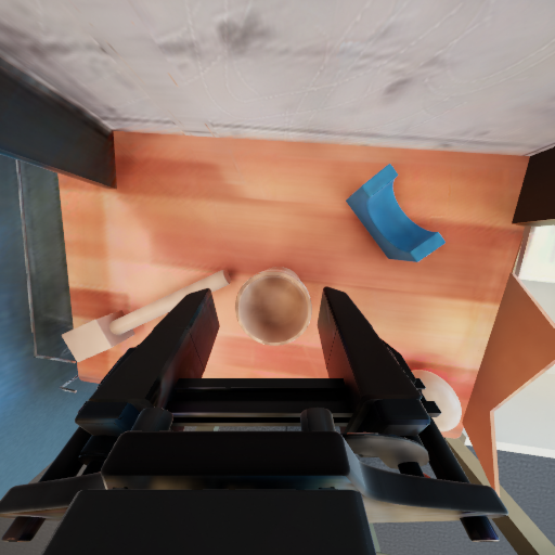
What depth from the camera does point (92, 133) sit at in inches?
5.35

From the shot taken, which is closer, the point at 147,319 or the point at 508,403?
the point at 147,319

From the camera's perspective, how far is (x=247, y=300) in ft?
0.40

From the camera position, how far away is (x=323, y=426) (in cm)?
2.3

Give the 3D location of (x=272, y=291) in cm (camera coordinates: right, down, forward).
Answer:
(-0.3, 0.9, 12.9)

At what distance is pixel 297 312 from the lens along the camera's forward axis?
12.4 cm

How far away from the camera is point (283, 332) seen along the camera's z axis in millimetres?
120

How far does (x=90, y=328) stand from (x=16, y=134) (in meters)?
0.13

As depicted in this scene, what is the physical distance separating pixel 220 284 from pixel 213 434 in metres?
0.14

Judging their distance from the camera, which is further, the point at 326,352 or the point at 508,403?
the point at 508,403

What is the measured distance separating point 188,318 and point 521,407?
361 millimetres

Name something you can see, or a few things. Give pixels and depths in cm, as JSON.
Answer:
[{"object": "blue block", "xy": [375, 206], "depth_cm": 12.5}, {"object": "beige container", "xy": [275, 296], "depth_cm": 13.0}, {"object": "beige wooden toy", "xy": [105, 339], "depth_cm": 15.1}]

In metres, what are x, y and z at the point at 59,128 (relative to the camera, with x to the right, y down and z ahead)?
(-0.136, -0.093, 0.116)

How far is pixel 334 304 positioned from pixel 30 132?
0.19 metres

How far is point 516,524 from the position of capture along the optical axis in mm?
250

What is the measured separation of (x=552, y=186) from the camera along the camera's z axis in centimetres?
12.0

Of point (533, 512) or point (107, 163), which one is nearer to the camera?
point (107, 163)

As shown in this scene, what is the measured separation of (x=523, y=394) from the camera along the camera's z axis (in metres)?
0.23
